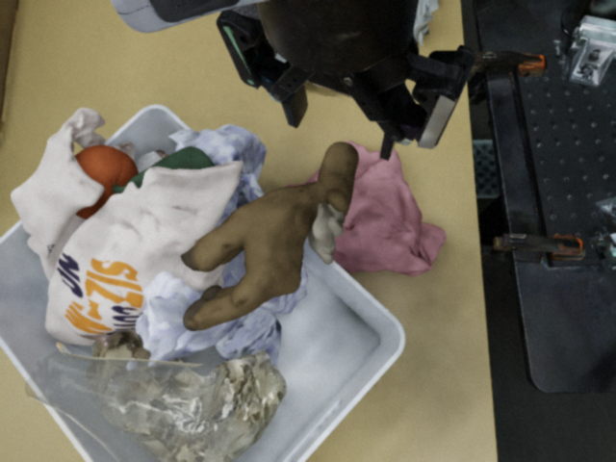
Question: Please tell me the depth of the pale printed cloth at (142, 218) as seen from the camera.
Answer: 16.5 inches

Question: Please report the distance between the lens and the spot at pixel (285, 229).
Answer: 15.6 inches

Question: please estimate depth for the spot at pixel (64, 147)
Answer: 16.5 inches

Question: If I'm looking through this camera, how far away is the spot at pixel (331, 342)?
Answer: 22.3 inches

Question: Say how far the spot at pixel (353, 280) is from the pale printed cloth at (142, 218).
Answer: 8.2 inches

